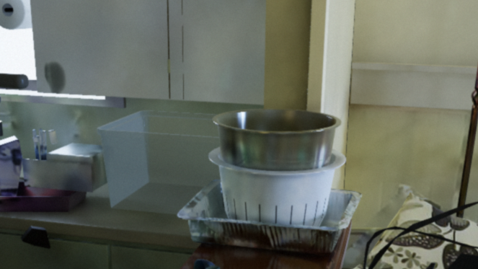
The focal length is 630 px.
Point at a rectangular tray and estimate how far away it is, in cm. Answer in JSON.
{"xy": [207, 220], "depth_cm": 114.3}
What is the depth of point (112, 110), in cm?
228.2
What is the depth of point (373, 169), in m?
2.122
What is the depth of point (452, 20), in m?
1.938
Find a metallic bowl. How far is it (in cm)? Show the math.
Pixel: (312, 150)
Edges: (219, 139), (333, 139)
Apparent size = 333 - 219 = 114 px
Actual size ≈ 21.1 cm
Depth = focal length · actual size / apparent size = 630 · 21.1 / 114 = 116.6 cm
